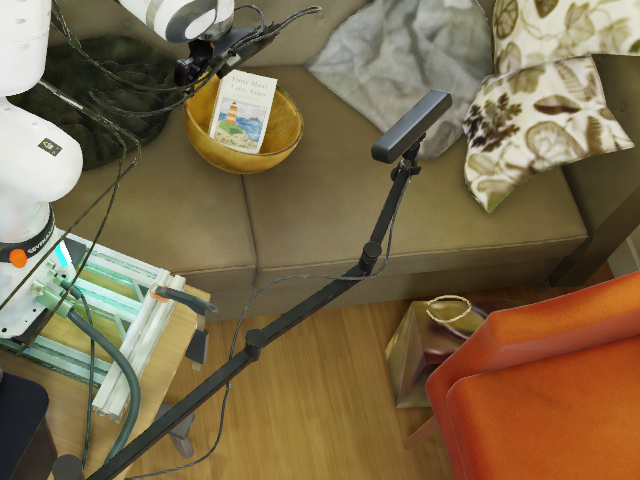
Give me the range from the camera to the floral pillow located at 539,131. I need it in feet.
6.8

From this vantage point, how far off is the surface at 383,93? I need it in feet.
7.3

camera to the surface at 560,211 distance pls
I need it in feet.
7.2

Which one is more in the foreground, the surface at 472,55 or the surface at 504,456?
surface at 504,456

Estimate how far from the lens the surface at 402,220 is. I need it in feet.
6.9

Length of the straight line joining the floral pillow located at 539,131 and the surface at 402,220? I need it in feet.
1.2

